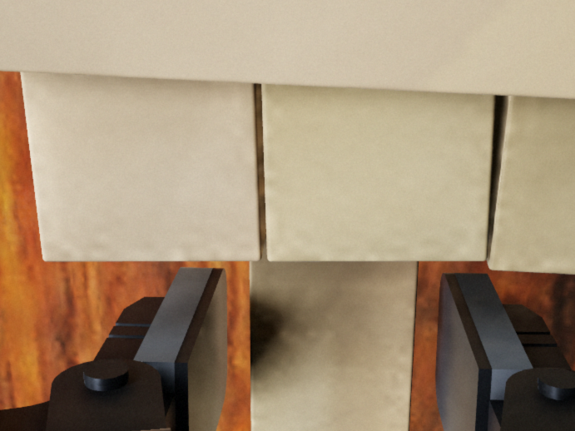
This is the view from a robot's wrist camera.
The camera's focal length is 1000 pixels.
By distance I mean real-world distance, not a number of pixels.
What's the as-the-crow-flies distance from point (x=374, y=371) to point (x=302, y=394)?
1.2 cm
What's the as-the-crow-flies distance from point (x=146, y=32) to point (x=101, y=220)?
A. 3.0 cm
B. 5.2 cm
A. 3.0 cm
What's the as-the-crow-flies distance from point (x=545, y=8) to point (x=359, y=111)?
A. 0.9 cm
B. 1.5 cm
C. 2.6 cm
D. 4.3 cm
C. 2.6 cm
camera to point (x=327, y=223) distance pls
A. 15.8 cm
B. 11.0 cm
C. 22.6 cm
B. 11.0 cm
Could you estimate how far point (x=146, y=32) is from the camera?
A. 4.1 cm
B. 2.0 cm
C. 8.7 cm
C. 8.7 cm
